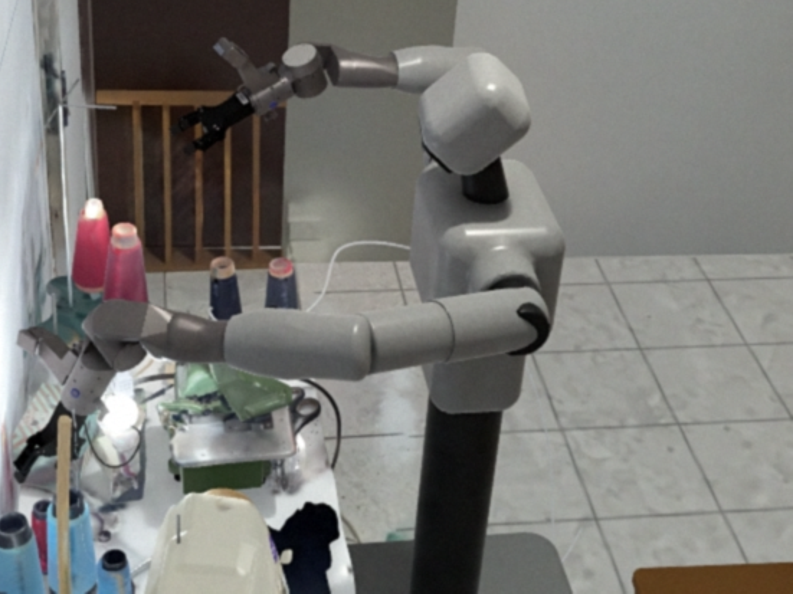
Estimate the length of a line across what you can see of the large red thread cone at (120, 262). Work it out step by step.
True span ≈ 6.4 cm
Edges: (106, 262), (143, 263)
Apparent span = √((143 - 106)² + (263 - 262)²) = 37 px
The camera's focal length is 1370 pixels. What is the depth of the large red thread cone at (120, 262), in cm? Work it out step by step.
Distance = focal length × true span / apparent span = 1370 × 6.4 / 37 = 237.0 cm
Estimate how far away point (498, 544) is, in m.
2.820
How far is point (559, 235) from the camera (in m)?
2.076
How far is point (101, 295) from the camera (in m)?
2.498
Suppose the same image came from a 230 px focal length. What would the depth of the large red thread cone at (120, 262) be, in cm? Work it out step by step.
Distance = focal length × true span / apparent span = 230 × 6.4 / 37 = 39.8 cm
